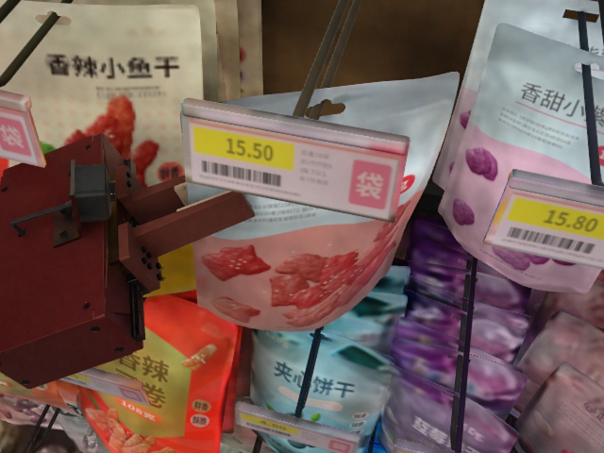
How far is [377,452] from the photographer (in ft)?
2.924

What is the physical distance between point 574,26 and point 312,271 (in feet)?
0.793

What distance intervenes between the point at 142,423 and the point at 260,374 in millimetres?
147

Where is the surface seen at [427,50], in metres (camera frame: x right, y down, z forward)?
(0.112, -0.158, 0.609)

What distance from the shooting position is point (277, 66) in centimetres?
65.8

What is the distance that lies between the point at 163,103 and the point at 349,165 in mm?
215

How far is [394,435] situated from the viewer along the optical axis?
68.8cm

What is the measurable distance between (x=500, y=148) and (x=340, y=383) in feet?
0.954

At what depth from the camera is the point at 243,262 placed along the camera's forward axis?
444mm

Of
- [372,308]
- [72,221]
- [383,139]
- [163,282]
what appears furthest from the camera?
[372,308]

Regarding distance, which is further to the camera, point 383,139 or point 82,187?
point 82,187

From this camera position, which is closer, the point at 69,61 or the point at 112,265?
the point at 112,265

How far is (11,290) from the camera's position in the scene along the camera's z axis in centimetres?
37.7

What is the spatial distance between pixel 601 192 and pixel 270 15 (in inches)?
15.83

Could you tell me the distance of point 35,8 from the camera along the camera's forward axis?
42.4 cm

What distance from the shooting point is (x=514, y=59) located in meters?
0.433

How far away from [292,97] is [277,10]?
28.6 centimetres

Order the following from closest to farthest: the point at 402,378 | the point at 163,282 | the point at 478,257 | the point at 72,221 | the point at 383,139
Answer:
1. the point at 383,139
2. the point at 72,221
3. the point at 478,257
4. the point at 163,282
5. the point at 402,378

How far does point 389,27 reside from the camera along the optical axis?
600mm

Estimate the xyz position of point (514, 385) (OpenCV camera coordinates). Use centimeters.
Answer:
(19.4, 14.5, 61.9)

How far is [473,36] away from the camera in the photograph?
58.8 cm

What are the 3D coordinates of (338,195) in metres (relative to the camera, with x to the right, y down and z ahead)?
(0.017, -0.014, 0.312)

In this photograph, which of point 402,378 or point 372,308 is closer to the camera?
point 402,378
